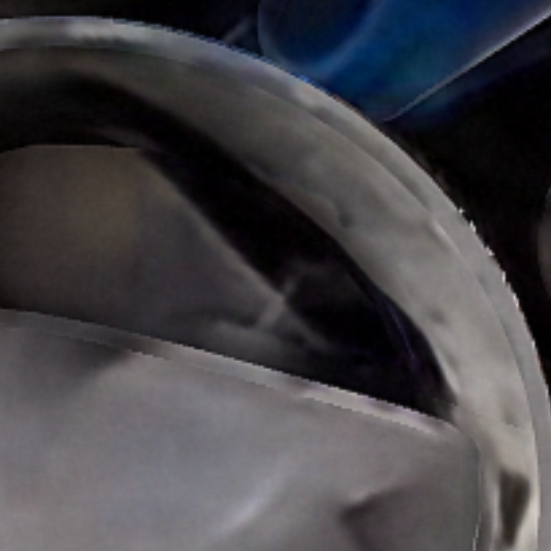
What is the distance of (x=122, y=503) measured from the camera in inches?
6.73

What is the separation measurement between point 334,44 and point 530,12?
0.238ft

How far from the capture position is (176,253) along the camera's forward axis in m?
0.220

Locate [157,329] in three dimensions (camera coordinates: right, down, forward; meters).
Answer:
(-0.038, 0.017, 0.218)

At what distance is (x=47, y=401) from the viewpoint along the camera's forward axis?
0.563 ft

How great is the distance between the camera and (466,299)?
0.622 feet

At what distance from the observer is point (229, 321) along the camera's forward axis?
0.224 metres

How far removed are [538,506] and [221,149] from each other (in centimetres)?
14.6

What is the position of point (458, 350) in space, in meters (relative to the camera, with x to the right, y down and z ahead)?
(0.057, 0.021, 0.211)

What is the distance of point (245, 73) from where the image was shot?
0.539 feet

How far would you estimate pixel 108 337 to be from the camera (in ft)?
0.612

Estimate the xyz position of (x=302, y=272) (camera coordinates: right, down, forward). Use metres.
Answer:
(0.009, -0.001, 0.230)

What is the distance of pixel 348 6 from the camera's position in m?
0.207

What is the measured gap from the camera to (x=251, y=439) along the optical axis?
0.185 m

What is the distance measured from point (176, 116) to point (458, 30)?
0.089m
